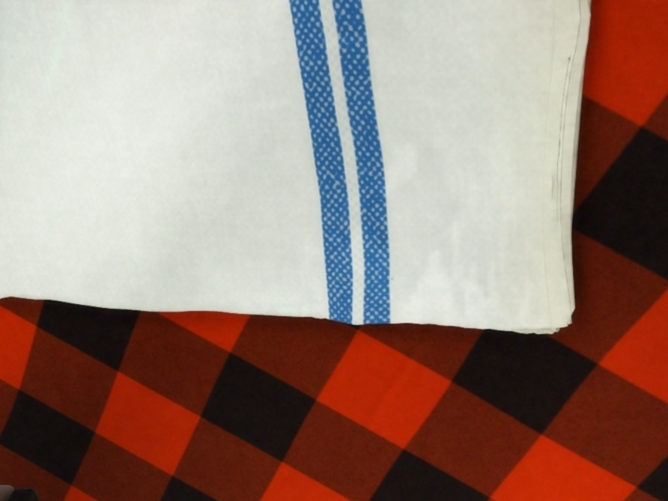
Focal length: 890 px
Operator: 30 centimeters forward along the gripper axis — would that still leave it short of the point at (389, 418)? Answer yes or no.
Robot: No.
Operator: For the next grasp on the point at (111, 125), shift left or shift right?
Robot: left
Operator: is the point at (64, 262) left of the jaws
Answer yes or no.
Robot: Yes.
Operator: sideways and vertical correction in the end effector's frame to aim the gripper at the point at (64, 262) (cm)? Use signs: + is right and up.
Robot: [-12.4, -7.2]
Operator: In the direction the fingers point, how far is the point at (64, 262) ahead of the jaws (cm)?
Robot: 21.0
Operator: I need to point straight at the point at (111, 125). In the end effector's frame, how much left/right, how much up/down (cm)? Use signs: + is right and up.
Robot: [-9.3, -1.3]
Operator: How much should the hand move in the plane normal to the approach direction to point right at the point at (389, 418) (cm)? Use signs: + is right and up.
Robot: [+0.5, -13.0]
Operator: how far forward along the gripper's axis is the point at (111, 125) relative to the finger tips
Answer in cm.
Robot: 20.0
